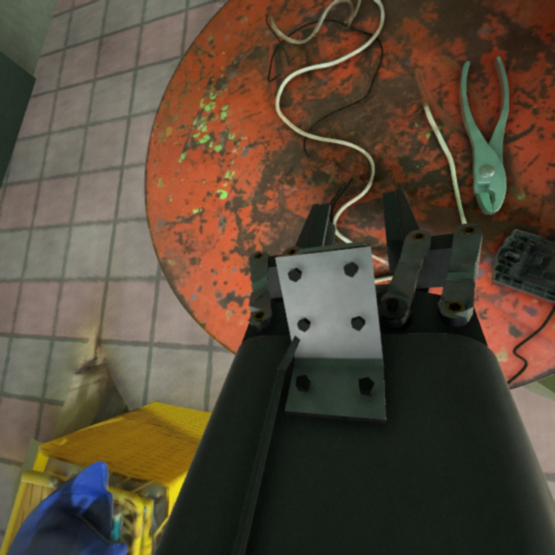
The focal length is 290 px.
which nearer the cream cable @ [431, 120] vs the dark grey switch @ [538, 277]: The dark grey switch.
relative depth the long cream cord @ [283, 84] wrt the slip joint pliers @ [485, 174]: 0.105 m.
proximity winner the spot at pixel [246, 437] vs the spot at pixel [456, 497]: The spot at pixel [456, 497].
